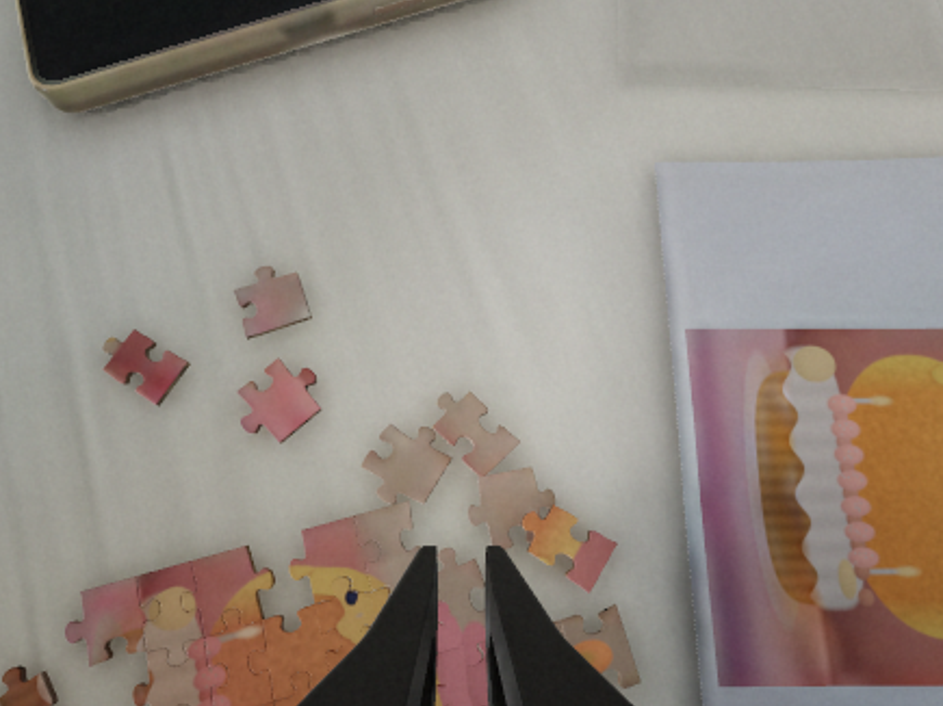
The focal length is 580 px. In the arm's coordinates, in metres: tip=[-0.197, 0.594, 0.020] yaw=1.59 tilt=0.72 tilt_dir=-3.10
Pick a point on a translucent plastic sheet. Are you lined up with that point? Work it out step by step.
Translucent plastic sheet: pixel (772, 27)
Going straight down, the gripper lands at: (464, 559)
Error right in the picture ≈ 0.103 m
Error up in the picture ≈ 0.170 m
Picture right, in the arm's axes = (cos(yaw), sin(yaw)) = (cos(1.59), sin(1.59)) = (-0.019, 1.000)
Picture up, in the arm's axes = (-sin(yaw), cos(yaw)) = (-1.000, -0.019)
Move = error right * picture right + error up * picture up = 0.103 * (-0.019, 1.000) + 0.170 * (-1.000, -0.019) = (-0.172, 0.100) m
Target = tip + move = (-0.197, 0.594) + (-0.172, 0.100) = (-0.369, 0.694) m
Distance to move = sqrt((-0.172)^2 + 0.100^2) = 0.199 m
Lined up (within 0.02 m)? 0.199 >= 0.02, so no
